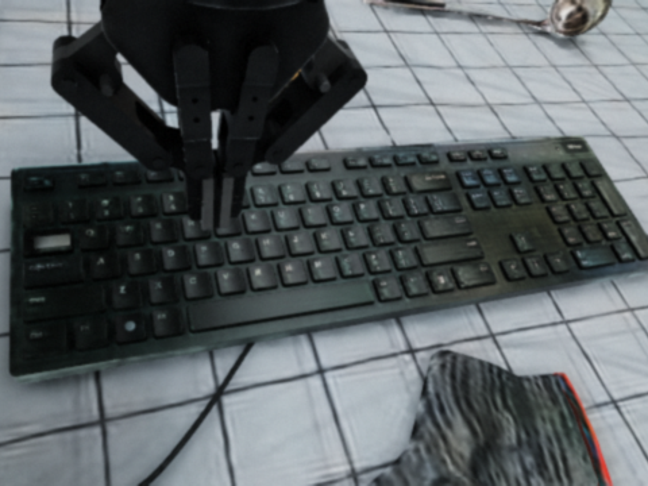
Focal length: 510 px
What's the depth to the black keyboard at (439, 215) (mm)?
359

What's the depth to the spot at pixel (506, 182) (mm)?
391

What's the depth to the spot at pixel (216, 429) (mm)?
257

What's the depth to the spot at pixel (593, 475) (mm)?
283

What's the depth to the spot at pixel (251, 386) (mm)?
274

